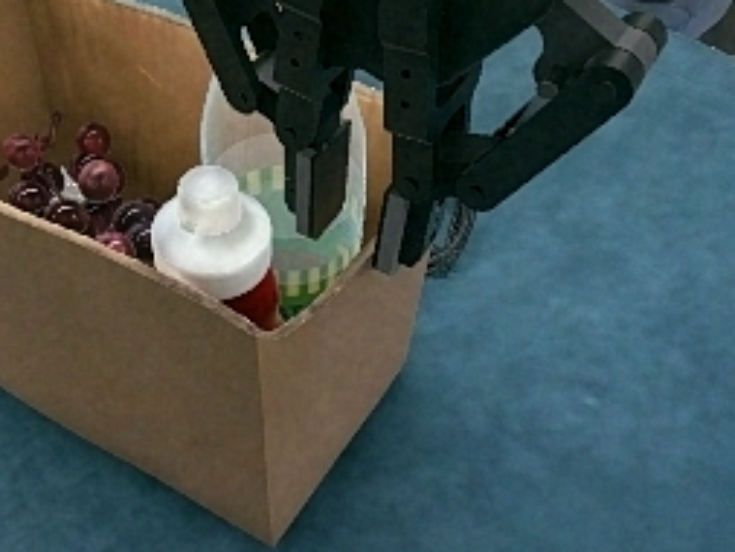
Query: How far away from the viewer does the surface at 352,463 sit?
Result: The depth of the surface at 352,463 is 41.3 centimeters.
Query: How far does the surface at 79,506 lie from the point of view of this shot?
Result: Measured from the camera, the surface at 79,506 is 38.2 centimeters away.
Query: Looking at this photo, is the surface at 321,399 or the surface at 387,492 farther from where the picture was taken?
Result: Between the surface at 321,399 and the surface at 387,492, the one lying at greater depth is the surface at 387,492.
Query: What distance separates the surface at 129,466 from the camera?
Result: The range from the camera to the surface at 129,466 is 39.8 centimeters.
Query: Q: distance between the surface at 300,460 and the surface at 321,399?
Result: The real-world distance between the surface at 300,460 and the surface at 321,399 is approximately 3.4 centimeters.
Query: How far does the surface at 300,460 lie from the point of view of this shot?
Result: The surface at 300,460 has a depth from the camera of 35.6 centimeters.
